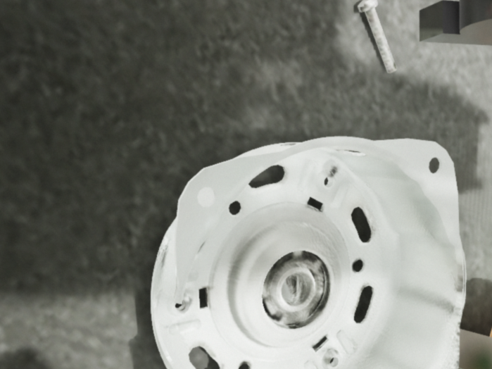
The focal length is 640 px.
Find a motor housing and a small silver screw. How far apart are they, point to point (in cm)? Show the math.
Motor housing: at (277, 314), depth ≈ 17.0 cm
Small silver screw: at (386, 53), depth ≈ 18.9 cm
Gap in the image plane ≈ 7.9 cm
Depth gap = 18.9 - 17.0 = 1.9 cm
Straight-line distance = √(gap in the image plane² + depth gap²) = √(7.9² + 1.9²) = 8.1 cm
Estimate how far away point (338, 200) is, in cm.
18.1
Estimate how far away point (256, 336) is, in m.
0.168
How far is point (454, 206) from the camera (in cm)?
16.7
